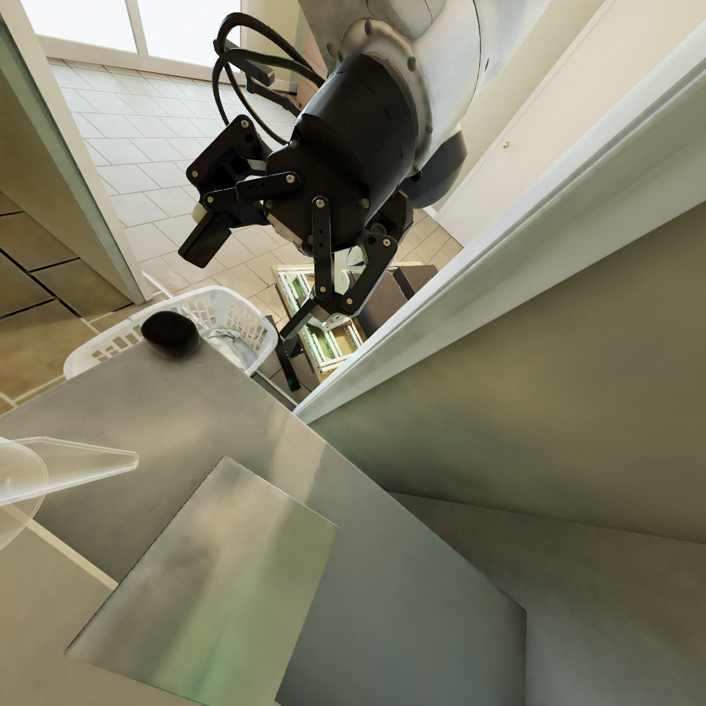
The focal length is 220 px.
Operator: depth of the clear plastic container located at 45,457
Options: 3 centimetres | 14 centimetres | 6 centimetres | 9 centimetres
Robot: 14 centimetres
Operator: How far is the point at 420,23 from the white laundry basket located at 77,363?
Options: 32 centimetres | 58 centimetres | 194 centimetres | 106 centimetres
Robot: 106 centimetres
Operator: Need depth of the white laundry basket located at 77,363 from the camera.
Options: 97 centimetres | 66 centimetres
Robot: 66 centimetres
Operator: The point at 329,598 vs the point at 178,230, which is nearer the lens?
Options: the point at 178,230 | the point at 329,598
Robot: the point at 329,598
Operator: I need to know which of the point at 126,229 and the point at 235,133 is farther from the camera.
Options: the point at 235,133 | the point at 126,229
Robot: the point at 126,229
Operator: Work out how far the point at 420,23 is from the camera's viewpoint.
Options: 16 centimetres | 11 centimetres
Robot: 11 centimetres
